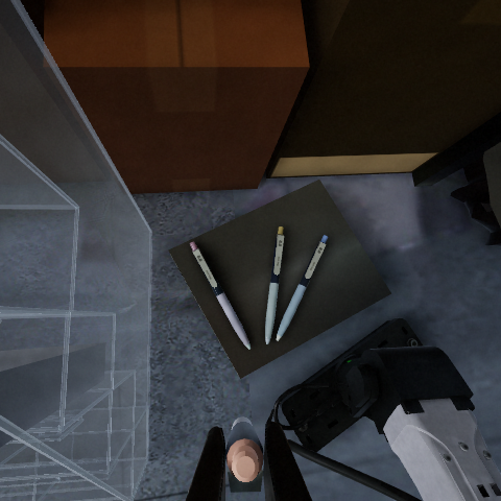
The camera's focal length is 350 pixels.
In gripper-forward terms, how far away is the pen at <305, 280> from the tips in millimetres? Answer: 297 mm.
In gripper-forward terms, how far away is the dark rectangular slab at <237, 249> from the tips in millimetres? Answer: 323 mm.
In gripper-forward terms, how far away is the pink topped pen at <235, 324> from the tips in millimetres? Answer: 257 mm.
How should I move, left or right, to get my gripper in line with the pen at <305, 280>? Answer: Right.
